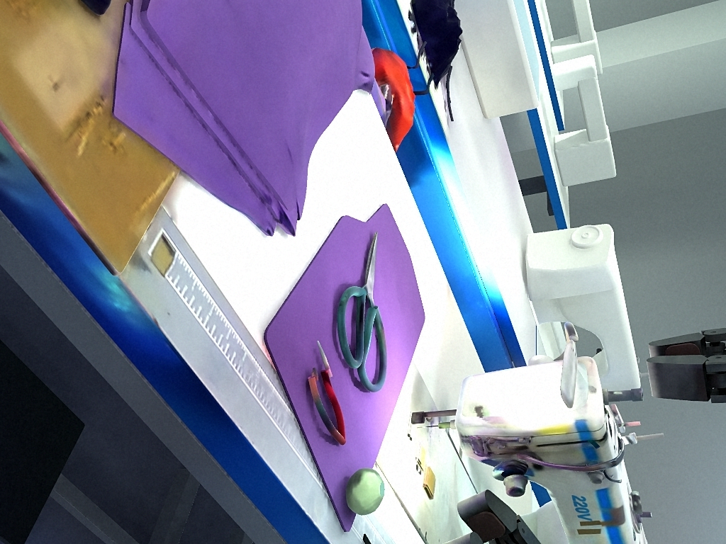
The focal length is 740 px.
Q1. What's the depth to the green handled scissors located at <358, 364>?
A1. 699 millimeters

Q2. How much farther than the red thread snips located at <327, 386> is pixel <443, 493> from the camera?
A2. 285 millimeters

Q3. How long would a straight line from the green handled scissors located at <358, 364> to the red thread snips located at <327, 386> be?
A3. 65 millimeters

Q4. Is it pixel <379, 82> or pixel <341, 432> that's closer to the camera?
A4. pixel <341, 432>

Q5. How far off is the pale green ball located at <363, 496> from whoever took this picture?
A5. 639 millimeters

Q6. Please report the distance between the lens and pixel <373, 69>.
A6. 876 millimeters

Q7. Relative to the camera, is pixel <719, 390> farther off than pixel <391, 290>?
A7. no

Q8. please estimate depth for pixel <233, 52>
A8. 553 millimeters

